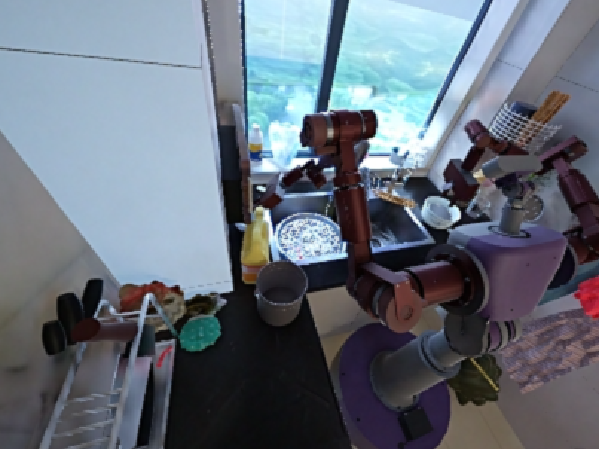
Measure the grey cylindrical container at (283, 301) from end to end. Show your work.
Physical size ~ 20.1 cm
Endpoints: (268, 324), (288, 262)
Apparent size = sqrt((288 - 268)**2 + (324 - 262)**2) = 65 px
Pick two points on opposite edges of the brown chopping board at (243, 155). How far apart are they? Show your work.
Physical size ~ 42.1 cm
Endpoints: (238, 105), (250, 224)
Apparent size = sqrt((250 - 238)**2 + (224 - 105)**2) = 120 px
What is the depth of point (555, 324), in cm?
98.7
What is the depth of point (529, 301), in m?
0.606
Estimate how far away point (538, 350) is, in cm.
100.6
